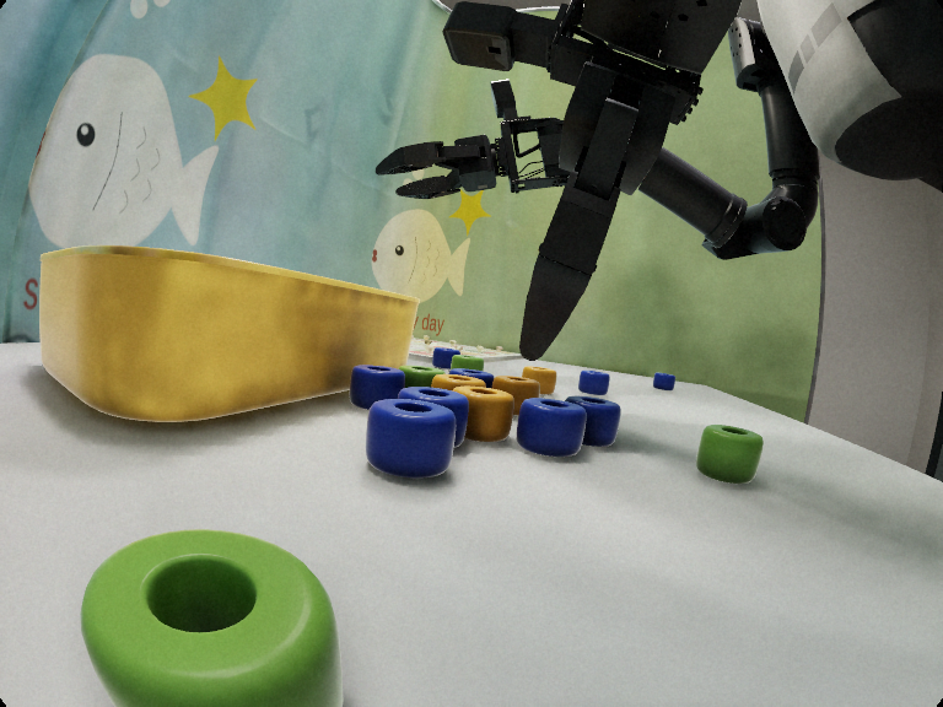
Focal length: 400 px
Query: How wide is the blue bead located at (398, 422) where the fingers would close on it, in cm? Return JSON.
Result: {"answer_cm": 2.7}
Query: Between the yellow box located at (154, 302) and the blue bead located at (398, 422), how far is it, in cm? Return JSON.
Result: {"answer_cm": 9.0}
Query: Camera distance of the green bead located at (736, 448), in cm? Return JSON.
Result: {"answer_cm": 12.7}
